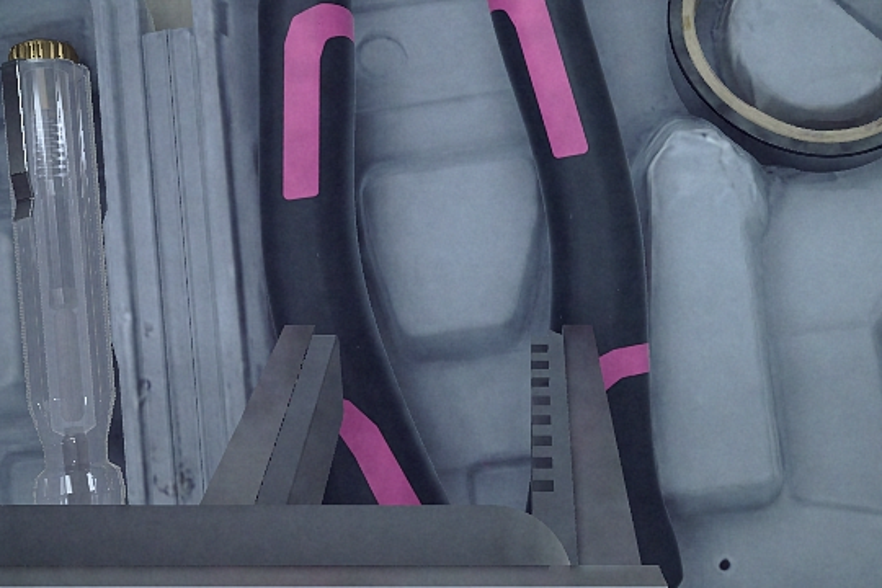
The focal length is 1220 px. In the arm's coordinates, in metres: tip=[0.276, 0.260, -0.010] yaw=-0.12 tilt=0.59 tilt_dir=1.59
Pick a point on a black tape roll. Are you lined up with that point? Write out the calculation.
Black tape roll: at (765, 142)
Where the gripper would land: (479, 392)
Error right in the image ≈ 0.043 m
Error up in the image ≈ 0.034 m
Image right, in the arm's axes = (cos(yaw), sin(yaw)) = (cos(-0.12), sin(-0.12)) = (0.993, -0.120)
Image up, in the arm's axes = (-sin(yaw), cos(yaw)) = (0.120, 0.993)
Move = error right × image right + error up × image up = 0.043 × (0.993, -0.120) + 0.034 × (0.120, 0.993) = (0.047, 0.029) m
Goal = tip + move = (0.276, 0.260) + (0.047, 0.029) = (0.323, 0.289) m
Length of the move = √(0.047² + 0.029²) = 0.055 m
Lined up (within 0.02 m)? 0.055 ≥ 0.02, so no
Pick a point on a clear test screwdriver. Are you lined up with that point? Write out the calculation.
Clear test screwdriver: at (44, 188)
Where the gripper would land: (479, 392)
Error right in the image ≈ -0.064 m
Error up in the image ≈ 0.030 m
Image right, in the arm's axes = (cos(yaw), sin(yaw)) = (cos(-0.12), sin(-0.12)) = (0.993, -0.120)
Image up, in the arm's axes = (-sin(yaw), cos(yaw)) = (0.120, 0.993)
Move = error right × image right + error up × image up = -0.064 × (0.993, -0.120) + 0.030 × (0.120, 0.993) = (-0.060, 0.037) m
Goal = tip + move = (0.276, 0.260) + (-0.060, 0.037) = (0.216, 0.297) m
Length of the move = √((-0.060)² + 0.037²) = 0.070 m
Lined up (within 0.02 m)? 0.070 ≥ 0.02, so no
